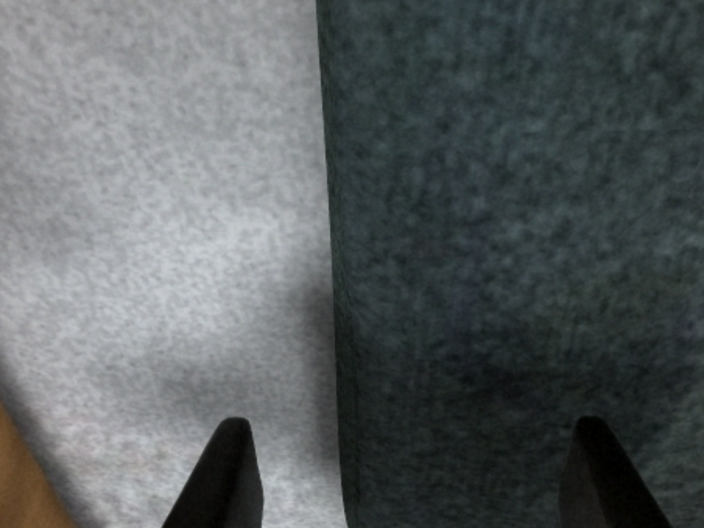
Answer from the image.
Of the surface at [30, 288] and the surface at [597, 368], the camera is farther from the surface at [30, 288].
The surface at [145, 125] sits 11.0 cm from the camera.
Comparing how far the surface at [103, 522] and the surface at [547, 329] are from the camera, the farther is the surface at [103, 522].
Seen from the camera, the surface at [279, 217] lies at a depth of 11.9 cm.
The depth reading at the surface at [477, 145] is 8.7 cm.
